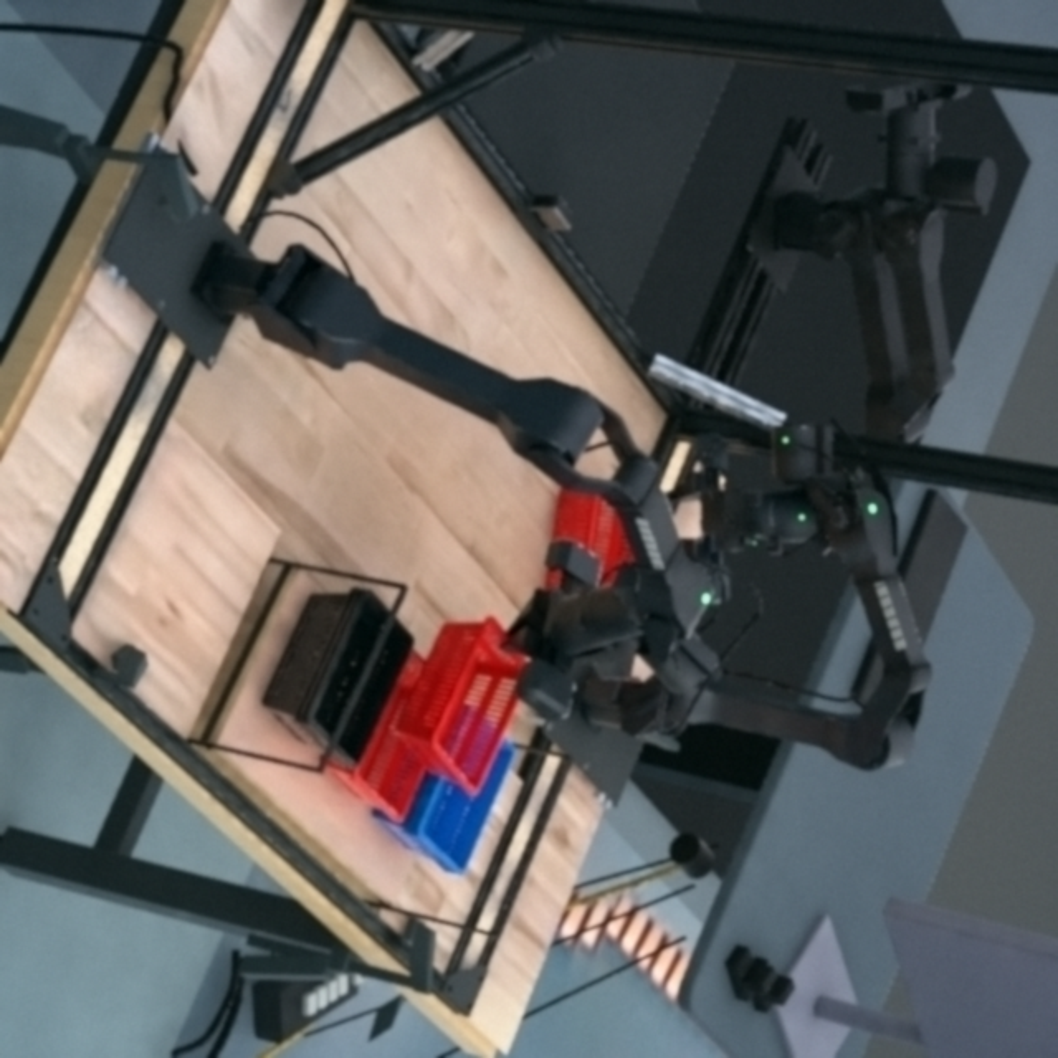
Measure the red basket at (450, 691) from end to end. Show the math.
Physical span ≈ 17.0 cm
Edge pixels: (430, 771), (499, 623)
Span in pixels = sqrt((499 - 430)^2 + (771 - 623)^2) = 163 px
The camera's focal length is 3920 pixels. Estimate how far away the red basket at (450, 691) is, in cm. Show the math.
Depth = focal length * physical span / span in pixels = 3920 * 17.0 / 163 = 408.8 cm
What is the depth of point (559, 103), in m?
4.309
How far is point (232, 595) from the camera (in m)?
3.936
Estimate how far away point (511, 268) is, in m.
4.302
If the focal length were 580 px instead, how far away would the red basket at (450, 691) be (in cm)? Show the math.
Depth = focal length * physical span / span in pixels = 580 * 17.0 / 163 = 60.5 cm
